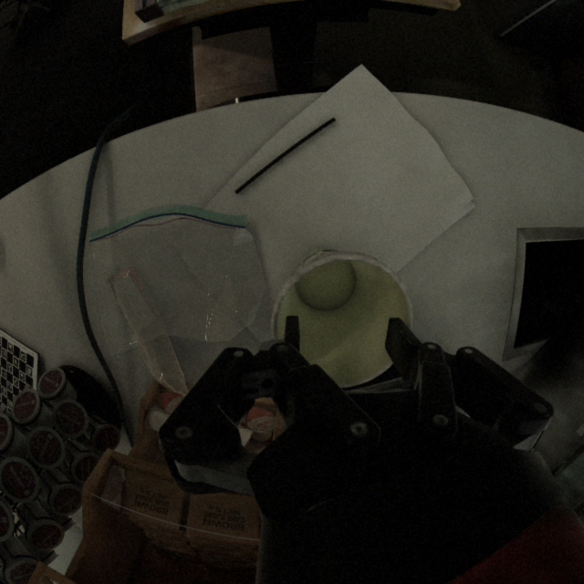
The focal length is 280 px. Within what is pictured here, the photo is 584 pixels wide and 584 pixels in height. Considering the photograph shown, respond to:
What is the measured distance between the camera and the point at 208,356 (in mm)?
314

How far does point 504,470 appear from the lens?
0.031 meters

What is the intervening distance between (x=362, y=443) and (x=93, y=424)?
396 mm

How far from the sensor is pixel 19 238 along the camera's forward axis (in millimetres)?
270

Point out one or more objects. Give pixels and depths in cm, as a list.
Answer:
- clear plastic bag (142, 255): 25.3 cm

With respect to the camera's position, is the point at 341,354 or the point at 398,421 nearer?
the point at 398,421

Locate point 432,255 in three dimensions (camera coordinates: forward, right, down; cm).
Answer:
(27.7, 15.1, -4.0)

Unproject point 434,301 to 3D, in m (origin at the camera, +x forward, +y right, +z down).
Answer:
(0.292, 0.162, 0.011)

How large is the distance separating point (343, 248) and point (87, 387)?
392 millimetres

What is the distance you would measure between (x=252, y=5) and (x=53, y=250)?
484mm

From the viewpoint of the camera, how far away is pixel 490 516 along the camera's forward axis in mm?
24

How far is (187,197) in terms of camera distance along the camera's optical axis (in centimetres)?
26.2

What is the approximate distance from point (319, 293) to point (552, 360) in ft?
1.191

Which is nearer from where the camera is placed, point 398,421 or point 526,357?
point 398,421

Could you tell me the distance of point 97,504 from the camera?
158 mm

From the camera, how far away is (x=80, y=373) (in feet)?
1.035

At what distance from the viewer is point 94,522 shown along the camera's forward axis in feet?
0.478

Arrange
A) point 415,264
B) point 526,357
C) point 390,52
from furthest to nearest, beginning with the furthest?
point 390,52
point 526,357
point 415,264
